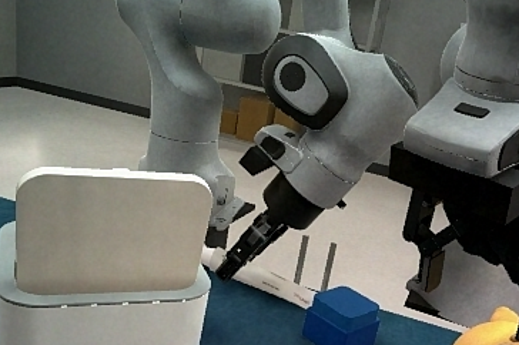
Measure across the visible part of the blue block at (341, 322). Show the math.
Physical size ~ 8.9 cm
Endpoints: (312, 305), (374, 341)
Size in pixels = sqrt((374 - 312)**2 + (341 - 305)**2) = 72 px
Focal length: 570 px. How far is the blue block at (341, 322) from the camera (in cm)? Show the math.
Depth = focal length * physical size / size in pixels = 570 * 8.9 / 72 = 70.5 cm
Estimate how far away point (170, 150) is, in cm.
88.1
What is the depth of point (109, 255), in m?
0.366
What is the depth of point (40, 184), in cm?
32.0
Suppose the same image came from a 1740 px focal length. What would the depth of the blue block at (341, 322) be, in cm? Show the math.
Depth = focal length * physical size / size in pixels = 1740 * 8.9 / 72 = 215.1 cm
